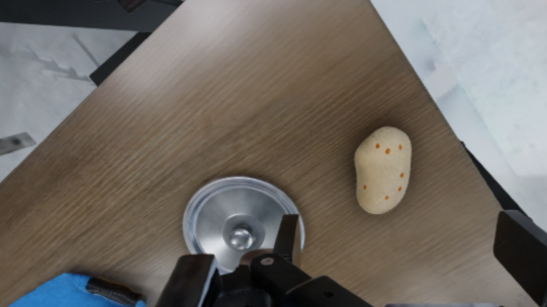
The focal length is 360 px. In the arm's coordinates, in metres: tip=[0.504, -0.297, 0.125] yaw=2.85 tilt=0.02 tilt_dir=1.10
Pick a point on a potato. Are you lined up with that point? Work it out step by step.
Potato: at (389, 146)
Going straight down, the gripper lands at: (371, 167)
Gap right in the image: about 0.012 m
Gap up in the image: about 0.013 m
Image right, in the arm's axes = (cos(yaw), sin(yaw)) = (cos(2.85), sin(2.85)) = (-0.958, 0.287)
Image up, in the arm's axes = (-sin(yaw), cos(yaw)) = (-0.287, -0.958)
Move = gap right * image right + gap up * image up = 0.012 * (-0.958, 0.287) + 0.013 * (-0.287, -0.958) = (-0.015, -0.009) m
Target = tip + move = (0.504, -0.297) + (-0.015, -0.009) = (0.489, -0.306) m
Distance to move = sqrt((-0.015)^2 + (-0.009)^2) = 0.017 m
Lined up (within 0.02 m)? 0.017 < 0.02, so yes
